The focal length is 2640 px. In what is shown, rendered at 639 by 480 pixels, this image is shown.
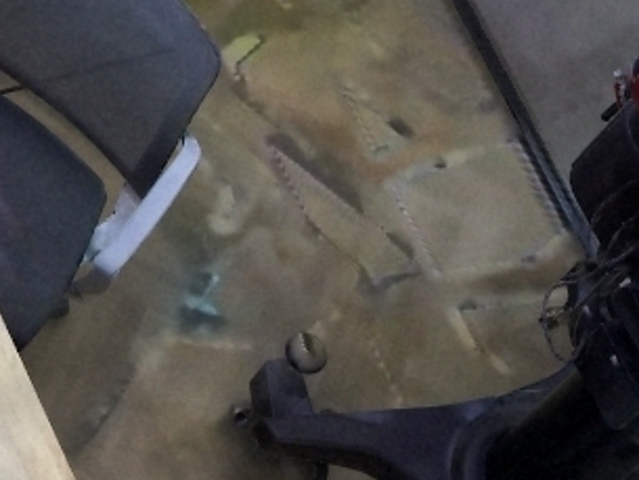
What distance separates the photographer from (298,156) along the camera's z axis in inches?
212.91

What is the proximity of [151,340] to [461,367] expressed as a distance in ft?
2.189

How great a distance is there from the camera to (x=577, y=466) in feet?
15.222

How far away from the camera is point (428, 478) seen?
481.8 cm

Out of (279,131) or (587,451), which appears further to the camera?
(279,131)

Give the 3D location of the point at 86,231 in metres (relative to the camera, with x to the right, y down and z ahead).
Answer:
(-0.398, -0.014, 4.537)

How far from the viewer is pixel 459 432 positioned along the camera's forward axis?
4897 millimetres

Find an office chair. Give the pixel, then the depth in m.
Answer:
[3,162], 4.536 m

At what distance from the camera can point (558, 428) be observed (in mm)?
4635

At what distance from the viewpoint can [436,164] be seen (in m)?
5.551

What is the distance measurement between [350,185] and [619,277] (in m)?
1.151

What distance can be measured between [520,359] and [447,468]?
588 mm

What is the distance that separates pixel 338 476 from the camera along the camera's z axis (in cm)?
504.8

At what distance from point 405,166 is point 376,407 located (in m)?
0.596

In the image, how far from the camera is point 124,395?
16.221ft

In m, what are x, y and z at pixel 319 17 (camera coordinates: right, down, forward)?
(0.000, -0.473, 5.624)
